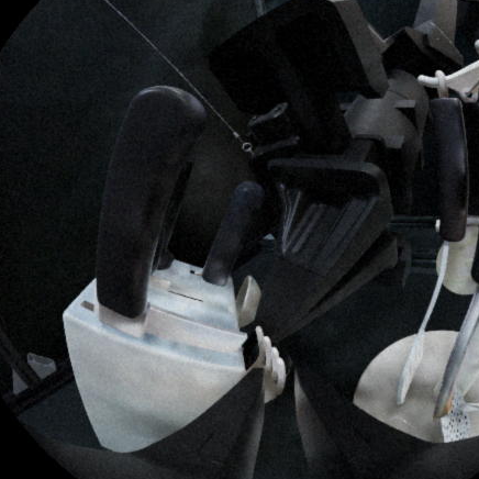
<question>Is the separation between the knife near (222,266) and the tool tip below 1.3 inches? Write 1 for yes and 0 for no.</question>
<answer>0</answer>
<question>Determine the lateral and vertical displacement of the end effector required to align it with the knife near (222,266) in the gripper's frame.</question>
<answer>1.1 inches to the left, 1.5 inches up</answer>
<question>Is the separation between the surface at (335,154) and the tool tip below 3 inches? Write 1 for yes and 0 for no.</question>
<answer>0</answer>
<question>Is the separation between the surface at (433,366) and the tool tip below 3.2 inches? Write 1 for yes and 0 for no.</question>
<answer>0</answer>
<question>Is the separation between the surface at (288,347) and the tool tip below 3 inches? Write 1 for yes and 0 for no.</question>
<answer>0</answer>
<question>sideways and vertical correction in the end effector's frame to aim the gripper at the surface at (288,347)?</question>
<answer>0.5 inches to the right, 2.0 inches down</answer>
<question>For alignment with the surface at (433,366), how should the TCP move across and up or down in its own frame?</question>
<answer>4.6 inches to the right, 1.8 inches down</answer>
